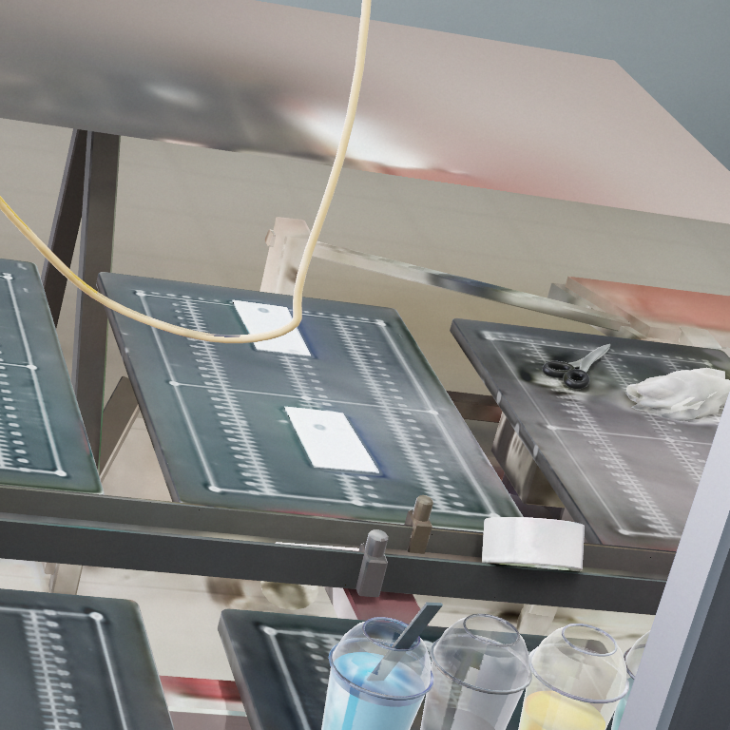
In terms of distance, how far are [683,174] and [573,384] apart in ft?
3.529

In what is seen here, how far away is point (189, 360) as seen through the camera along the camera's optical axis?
273.3cm

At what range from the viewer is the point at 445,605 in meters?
4.098

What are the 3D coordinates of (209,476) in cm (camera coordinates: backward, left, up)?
(-246.9, 16.5, -11.9)

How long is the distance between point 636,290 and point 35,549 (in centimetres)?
206.1

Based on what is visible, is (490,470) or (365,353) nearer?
(490,470)

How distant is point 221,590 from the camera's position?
3951 mm

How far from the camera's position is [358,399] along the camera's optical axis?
9.011 ft

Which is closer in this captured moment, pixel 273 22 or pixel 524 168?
pixel 524 168

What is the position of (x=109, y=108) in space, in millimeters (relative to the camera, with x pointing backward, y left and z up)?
(-3503, 385, 387)

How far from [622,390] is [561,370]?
0.082m

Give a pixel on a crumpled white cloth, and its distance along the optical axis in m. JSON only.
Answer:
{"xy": [660, 396], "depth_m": 2.928}

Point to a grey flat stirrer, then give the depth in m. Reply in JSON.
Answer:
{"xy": [405, 637], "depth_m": 1.894}

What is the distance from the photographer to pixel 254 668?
2136 millimetres

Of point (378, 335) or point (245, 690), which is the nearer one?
point (245, 690)

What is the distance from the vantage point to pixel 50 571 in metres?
3.792

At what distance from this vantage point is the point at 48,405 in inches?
99.70

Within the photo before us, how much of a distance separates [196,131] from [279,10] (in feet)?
2.670

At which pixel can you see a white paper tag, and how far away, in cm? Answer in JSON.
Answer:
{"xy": [330, 432], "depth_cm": 263.6}

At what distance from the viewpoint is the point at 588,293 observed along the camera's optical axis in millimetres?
4048
